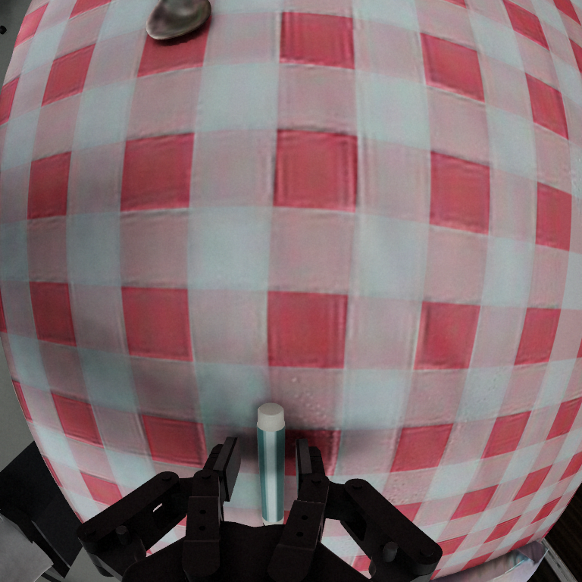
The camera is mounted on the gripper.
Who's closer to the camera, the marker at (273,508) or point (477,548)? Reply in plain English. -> In this photo, of the marker at (273,508) and point (477,548), the one closer to the camera is the marker at (273,508).
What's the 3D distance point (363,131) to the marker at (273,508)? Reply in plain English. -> Measured point to point, point (363,131) and the marker at (273,508) are 22.8 centimeters apart.
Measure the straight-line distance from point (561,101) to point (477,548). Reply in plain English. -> Going straight from point (561,101) to point (477,548) covers 44.7 centimeters.
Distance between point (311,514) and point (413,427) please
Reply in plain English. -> A string stretched from point (311,514) to point (413,427) would measure 10.0 centimeters.
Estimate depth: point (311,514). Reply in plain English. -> Measured from the camera, point (311,514) is 8.8 centimeters away.
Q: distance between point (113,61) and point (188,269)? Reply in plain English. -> The straight-line distance between point (113,61) and point (188,269) is 14.3 centimeters.
